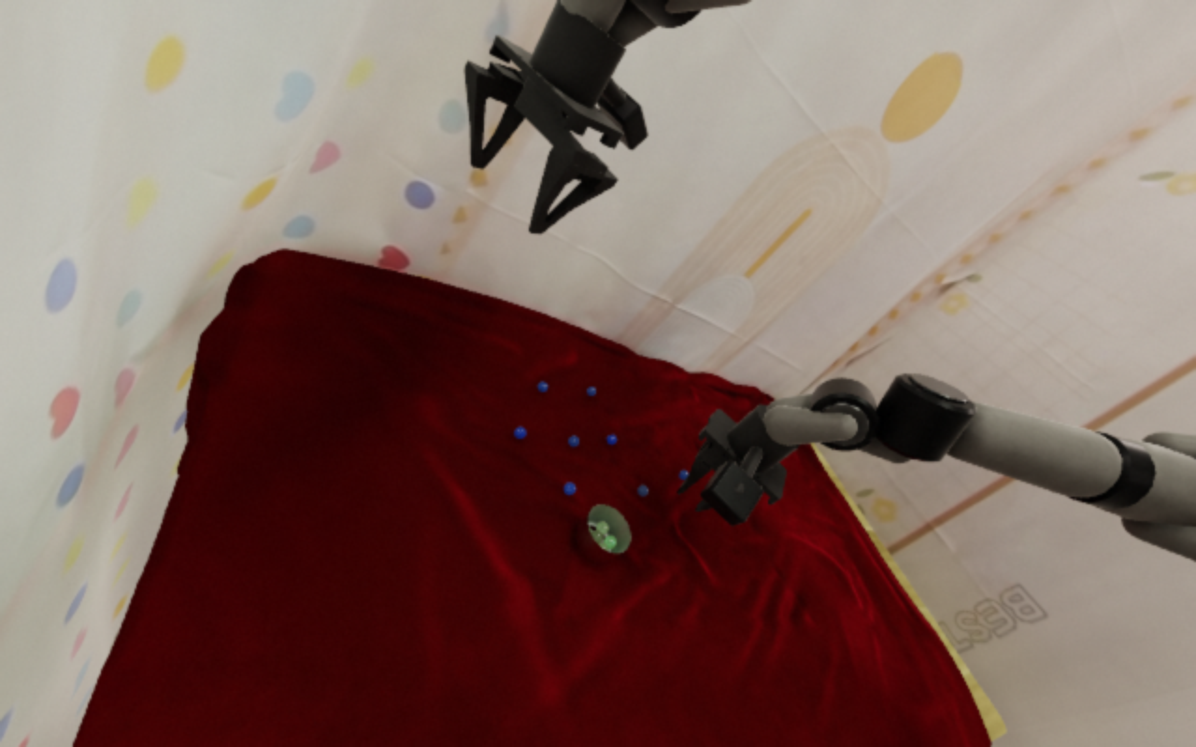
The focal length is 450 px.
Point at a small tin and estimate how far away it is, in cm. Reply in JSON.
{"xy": [613, 518], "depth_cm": 48.1}
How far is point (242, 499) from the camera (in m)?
0.33
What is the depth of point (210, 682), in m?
0.26
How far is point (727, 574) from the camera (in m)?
0.55
